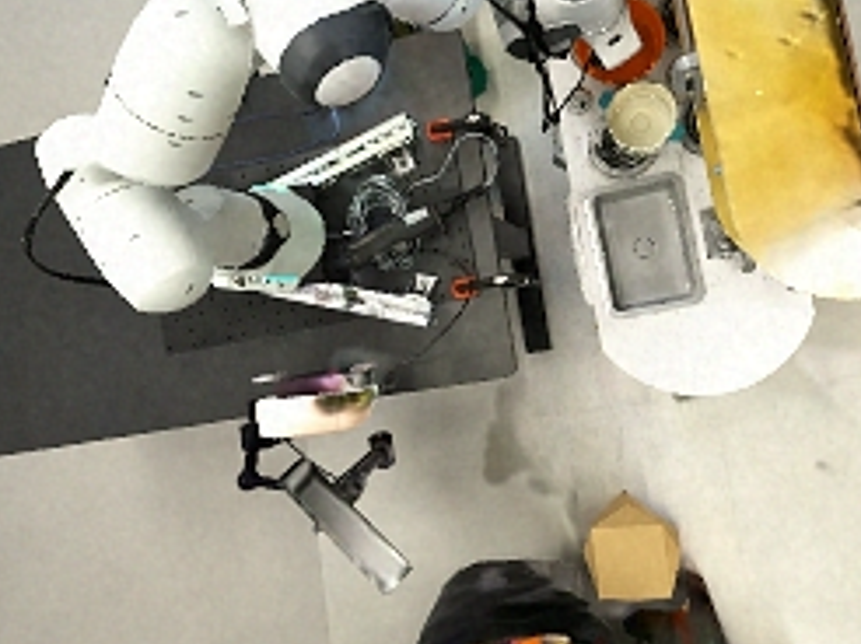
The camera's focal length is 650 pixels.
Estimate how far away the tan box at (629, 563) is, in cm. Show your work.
True size ~ 23.8 cm
Endpoints: (622, 601), (642, 504)
Apparent size = sqrt((642 - 622)**2 + (601 - 504)**2) = 99 px
Depth = focal length * true size / apparent size = 650 * 23.8 / 99 = 156.3 cm
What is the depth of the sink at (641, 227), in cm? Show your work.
True size ~ 25.4 cm
Endpoints: (632, 179), (657, 310)
Apparent size = sqrt((657 - 632)**2 + (310 - 179)**2) = 133 px
Depth = focal length * true size / apparent size = 650 * 25.4 / 133 = 124.1 cm
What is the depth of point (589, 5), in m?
0.847
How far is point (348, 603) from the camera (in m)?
1.936
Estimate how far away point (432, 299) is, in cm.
106.0
